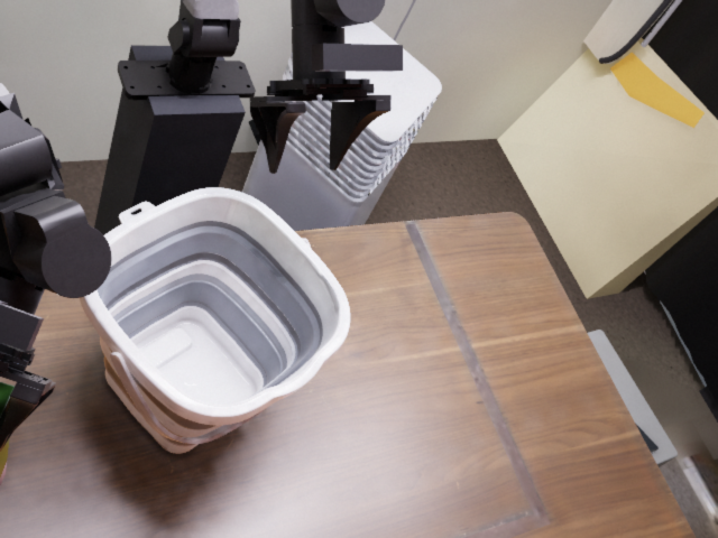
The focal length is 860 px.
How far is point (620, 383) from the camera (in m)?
2.06
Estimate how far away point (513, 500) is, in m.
1.08
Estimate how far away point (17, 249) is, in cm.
66.1
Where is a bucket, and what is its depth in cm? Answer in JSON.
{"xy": [210, 293], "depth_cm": 101.8}
